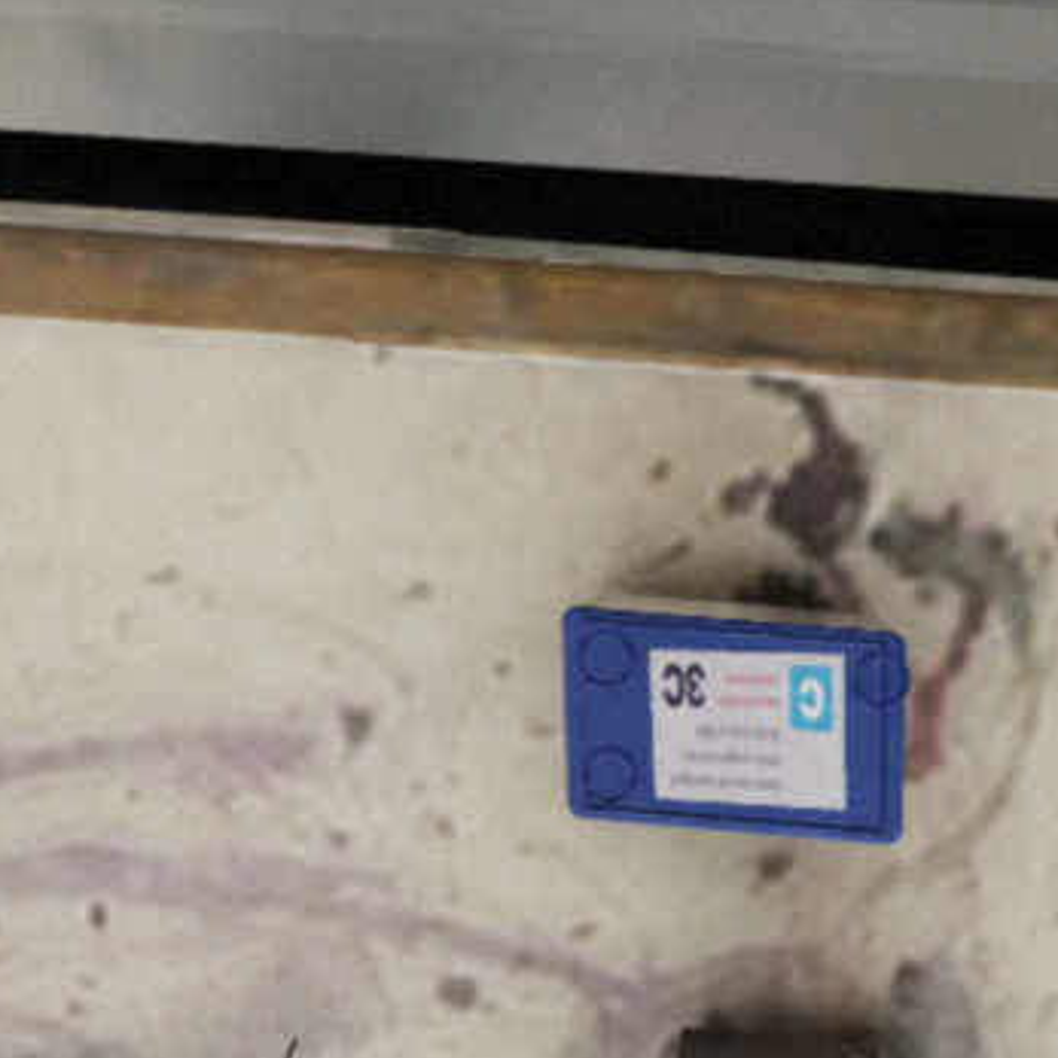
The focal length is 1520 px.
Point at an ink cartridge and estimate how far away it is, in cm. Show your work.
Pixel: (654, 721)
Edges: (564, 704), (905, 732)
Span in pixels = √((905 − 564)² + (732 − 704)²) = 342 px
Real span ≈ 4.4 cm
Depth = focal length × real span / span in pixels = 1520 × 4.4 / 342 = 19.6 cm
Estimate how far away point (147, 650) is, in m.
0.235
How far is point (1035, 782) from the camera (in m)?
0.235
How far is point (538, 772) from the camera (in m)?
0.237
